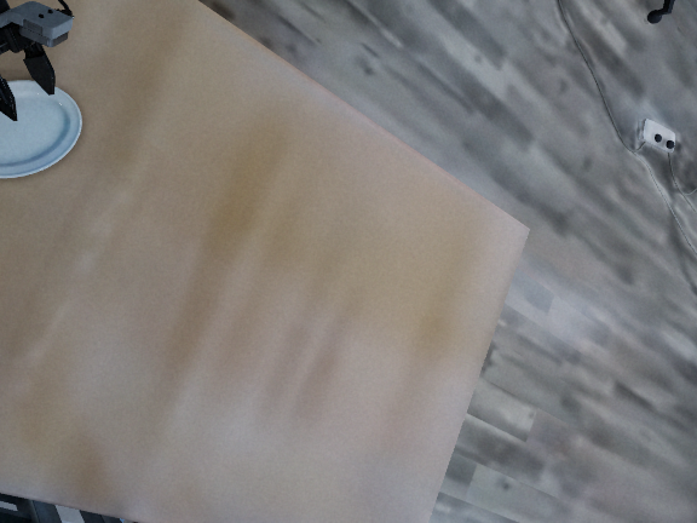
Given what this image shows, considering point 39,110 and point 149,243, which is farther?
point 149,243

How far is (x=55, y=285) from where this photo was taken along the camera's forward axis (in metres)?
0.942

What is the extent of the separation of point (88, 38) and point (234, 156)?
0.908ft

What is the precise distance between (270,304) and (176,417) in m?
0.242

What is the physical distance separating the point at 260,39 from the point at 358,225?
0.956 meters

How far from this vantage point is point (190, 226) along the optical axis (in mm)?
1042

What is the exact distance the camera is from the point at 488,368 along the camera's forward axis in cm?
242.7

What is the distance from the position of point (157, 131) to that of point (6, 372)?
0.419 meters

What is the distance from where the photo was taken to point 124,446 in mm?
1001

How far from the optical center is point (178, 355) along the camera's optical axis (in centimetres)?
104.0

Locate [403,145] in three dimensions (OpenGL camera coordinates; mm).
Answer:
(110, 230, -1256)

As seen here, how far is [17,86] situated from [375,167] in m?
0.614

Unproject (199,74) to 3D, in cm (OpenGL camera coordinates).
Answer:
(-24.3, 30.5, -104.0)

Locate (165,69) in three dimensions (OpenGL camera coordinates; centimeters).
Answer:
(-29.0, 30.4, -101.2)

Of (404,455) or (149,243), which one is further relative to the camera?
(404,455)

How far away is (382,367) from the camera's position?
1250 mm

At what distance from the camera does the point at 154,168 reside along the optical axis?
39.71 inches

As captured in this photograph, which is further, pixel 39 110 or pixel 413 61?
pixel 413 61

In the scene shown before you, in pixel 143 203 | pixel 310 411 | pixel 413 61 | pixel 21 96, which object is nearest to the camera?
pixel 21 96

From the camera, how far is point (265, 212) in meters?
1.109

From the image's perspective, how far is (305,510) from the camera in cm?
117.2

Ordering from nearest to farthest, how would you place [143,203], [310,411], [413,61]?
[143,203] → [310,411] → [413,61]

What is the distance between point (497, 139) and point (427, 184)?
4.052ft
